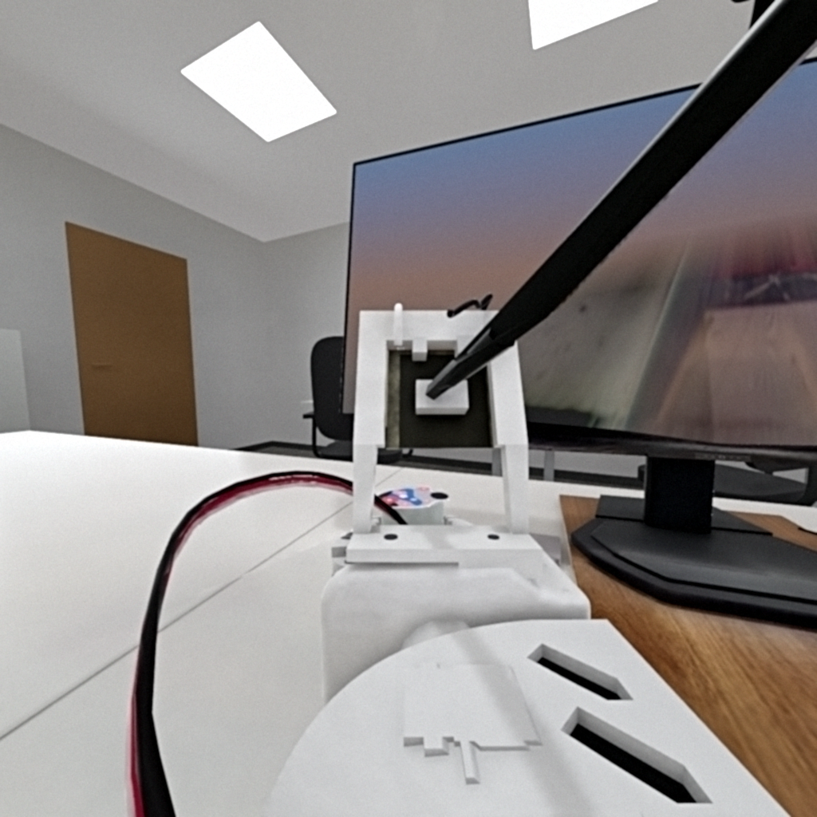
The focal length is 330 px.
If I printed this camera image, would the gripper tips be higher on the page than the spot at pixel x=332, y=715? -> Yes.
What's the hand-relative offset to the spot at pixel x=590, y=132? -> 0.171 m right, 0.324 m up and 0.143 m forward from the fingertips.
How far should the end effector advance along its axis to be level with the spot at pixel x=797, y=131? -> Approximately 0.094 m.
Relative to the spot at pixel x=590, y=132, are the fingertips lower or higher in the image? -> The fingertips are lower in the image.
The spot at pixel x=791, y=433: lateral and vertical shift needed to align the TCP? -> 0.294 m right and 0.041 m up to line up with the spot at pixel x=791, y=433.
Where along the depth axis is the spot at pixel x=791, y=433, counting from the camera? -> I'd estimate 0.259 m.
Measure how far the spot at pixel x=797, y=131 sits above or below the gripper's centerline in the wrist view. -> Around 0.285 m up, I think.
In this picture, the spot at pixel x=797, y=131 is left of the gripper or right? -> Looks like right.
